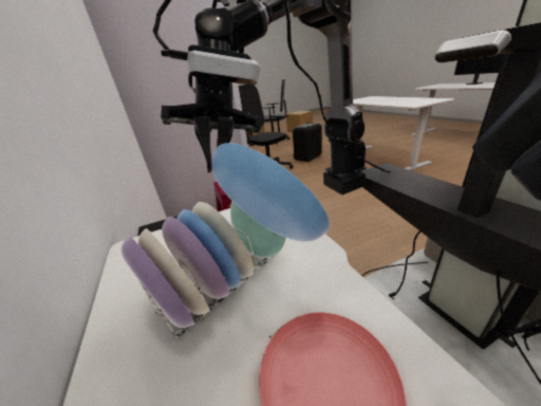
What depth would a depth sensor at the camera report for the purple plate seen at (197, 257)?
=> around 38.6 centimetres
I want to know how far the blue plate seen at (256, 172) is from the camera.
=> around 25.4 centimetres
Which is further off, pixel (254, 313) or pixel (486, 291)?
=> pixel (486, 291)
